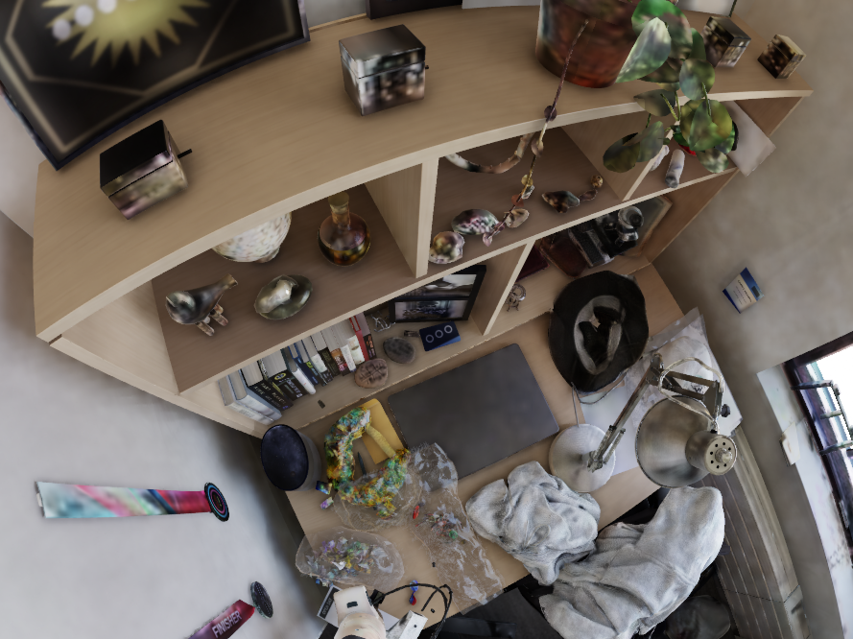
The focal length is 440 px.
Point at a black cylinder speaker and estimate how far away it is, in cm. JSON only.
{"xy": [296, 450], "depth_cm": 86.1}
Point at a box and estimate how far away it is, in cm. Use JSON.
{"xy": [132, 173], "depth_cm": 27.5}
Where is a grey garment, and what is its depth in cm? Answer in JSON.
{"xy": [675, 556], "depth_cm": 80.4}
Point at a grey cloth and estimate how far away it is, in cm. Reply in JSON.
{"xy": [530, 498], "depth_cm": 93.2}
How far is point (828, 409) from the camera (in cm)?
104.1
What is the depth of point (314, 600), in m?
1.032
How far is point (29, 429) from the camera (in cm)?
33.6
